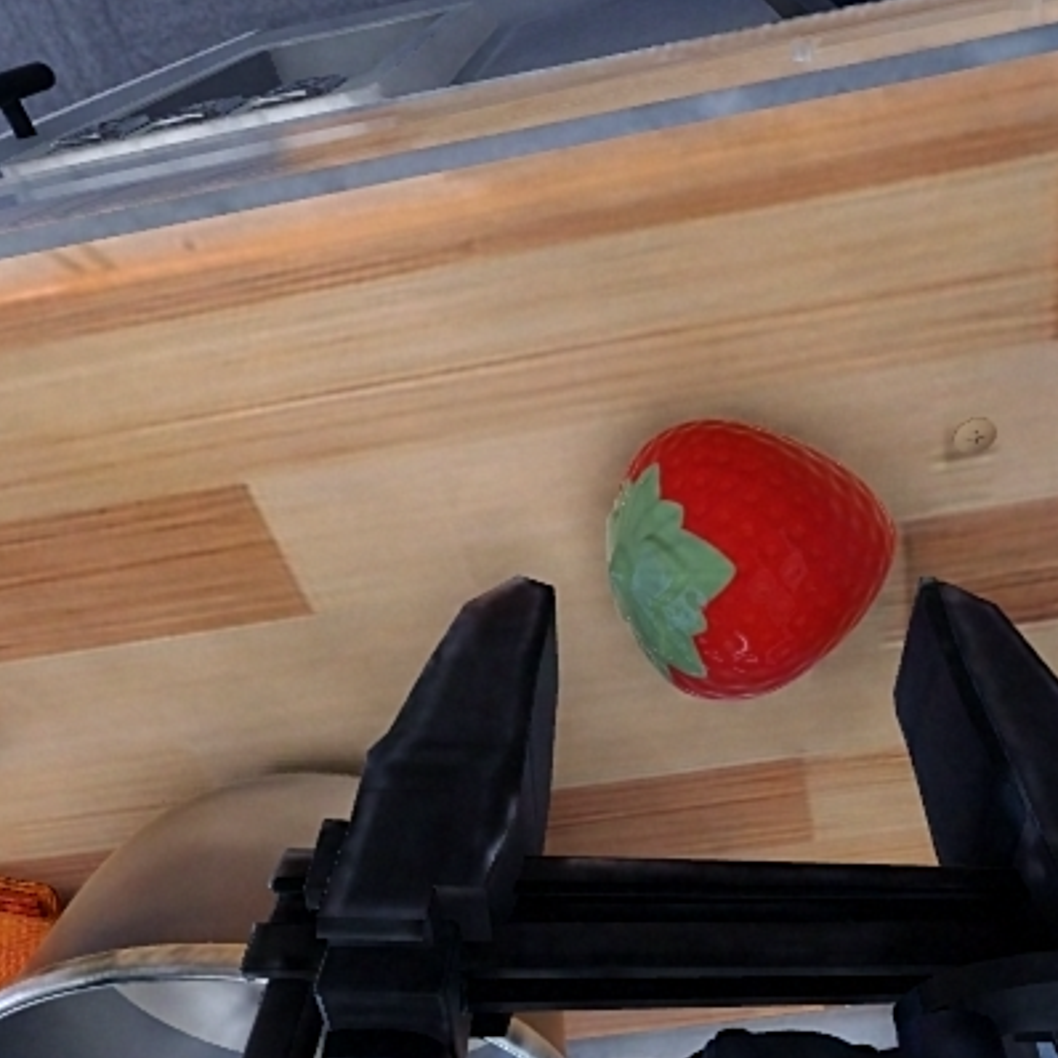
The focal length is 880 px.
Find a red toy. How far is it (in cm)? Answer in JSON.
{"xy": [761, 596], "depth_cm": 11.2}
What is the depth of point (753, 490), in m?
0.116
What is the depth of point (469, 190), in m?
0.124
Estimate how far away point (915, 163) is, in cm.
12.3
